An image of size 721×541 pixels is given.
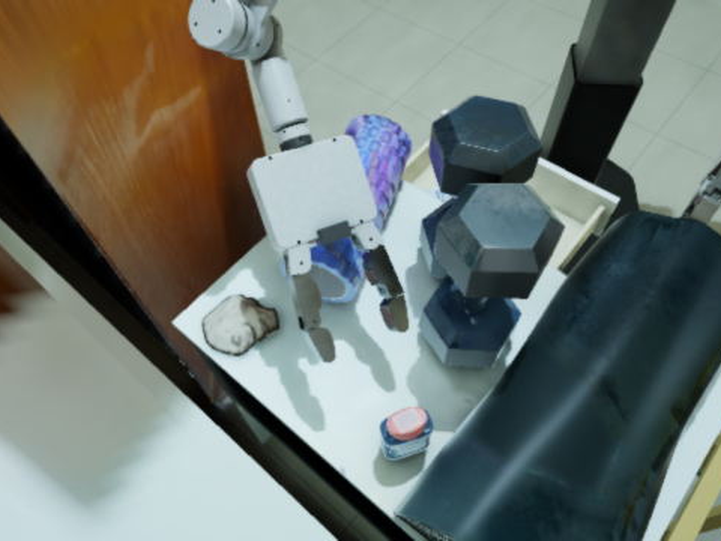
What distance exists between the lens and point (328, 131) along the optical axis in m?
2.304

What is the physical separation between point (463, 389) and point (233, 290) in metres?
0.435

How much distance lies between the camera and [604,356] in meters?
0.794

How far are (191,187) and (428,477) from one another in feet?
2.284

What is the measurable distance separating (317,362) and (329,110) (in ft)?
5.362

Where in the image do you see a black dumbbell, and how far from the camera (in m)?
(473,325), 0.865 m

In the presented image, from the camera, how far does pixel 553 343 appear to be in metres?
0.833

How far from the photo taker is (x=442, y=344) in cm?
88.3

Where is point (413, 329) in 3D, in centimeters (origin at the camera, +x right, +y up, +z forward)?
(8.9, -10.1, 97.7)

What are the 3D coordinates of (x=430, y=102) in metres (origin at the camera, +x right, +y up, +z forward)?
(0.284, 0.686, 2.366)

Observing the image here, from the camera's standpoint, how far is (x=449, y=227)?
0.695m

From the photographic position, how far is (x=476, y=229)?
2.221 ft

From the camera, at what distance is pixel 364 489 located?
0.845 metres

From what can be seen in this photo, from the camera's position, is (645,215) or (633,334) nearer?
(633,334)

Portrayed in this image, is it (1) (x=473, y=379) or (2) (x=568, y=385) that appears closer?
(2) (x=568, y=385)

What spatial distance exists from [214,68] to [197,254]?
0.421 metres

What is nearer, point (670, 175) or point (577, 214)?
point (577, 214)

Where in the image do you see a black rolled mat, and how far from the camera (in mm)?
[559,421], 751 mm

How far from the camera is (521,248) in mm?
661
